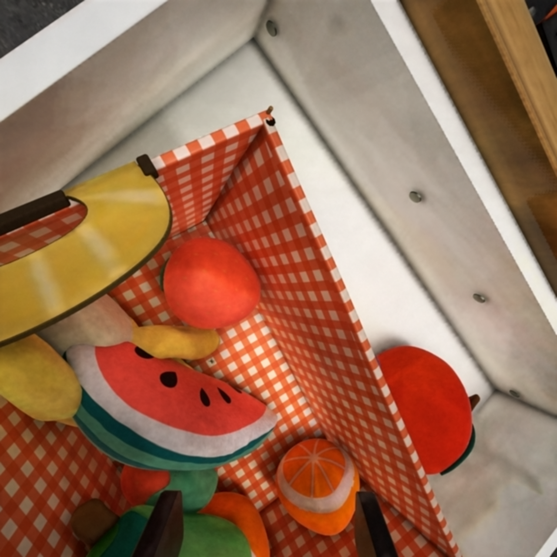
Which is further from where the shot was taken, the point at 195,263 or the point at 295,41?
the point at 295,41

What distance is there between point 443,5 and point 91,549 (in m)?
0.28

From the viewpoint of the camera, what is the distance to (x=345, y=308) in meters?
0.14

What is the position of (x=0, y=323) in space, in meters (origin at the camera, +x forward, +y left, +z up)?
(0.083, 0.070, -0.011)

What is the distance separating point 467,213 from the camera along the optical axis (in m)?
0.18

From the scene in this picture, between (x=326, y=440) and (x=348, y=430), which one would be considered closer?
(x=348, y=430)

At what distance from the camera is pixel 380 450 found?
0.616 ft

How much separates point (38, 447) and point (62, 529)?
4.0cm

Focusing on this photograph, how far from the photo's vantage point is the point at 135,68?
0.14m

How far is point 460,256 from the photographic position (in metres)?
0.22

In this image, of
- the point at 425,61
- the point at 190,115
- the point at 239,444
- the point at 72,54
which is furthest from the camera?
the point at 190,115

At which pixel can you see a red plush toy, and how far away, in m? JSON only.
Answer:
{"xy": [201, 281], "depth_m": 0.159}

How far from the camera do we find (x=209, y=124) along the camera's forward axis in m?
0.21

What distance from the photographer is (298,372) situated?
0.23 m

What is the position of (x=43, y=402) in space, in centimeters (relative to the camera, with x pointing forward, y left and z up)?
(13.0, 9.3, -4.9)

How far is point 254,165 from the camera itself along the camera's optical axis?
0.14 metres

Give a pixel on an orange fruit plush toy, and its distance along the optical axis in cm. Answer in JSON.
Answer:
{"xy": [321, 505], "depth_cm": 20.2}

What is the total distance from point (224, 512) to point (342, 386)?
0.11 metres

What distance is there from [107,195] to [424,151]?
0.15 m
